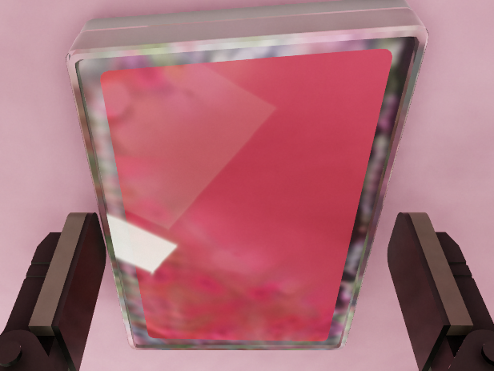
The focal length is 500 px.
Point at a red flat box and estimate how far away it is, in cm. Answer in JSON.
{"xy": [321, 9], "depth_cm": 11.4}
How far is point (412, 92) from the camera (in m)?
0.114
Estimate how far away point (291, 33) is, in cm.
10.6
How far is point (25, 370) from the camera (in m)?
0.101
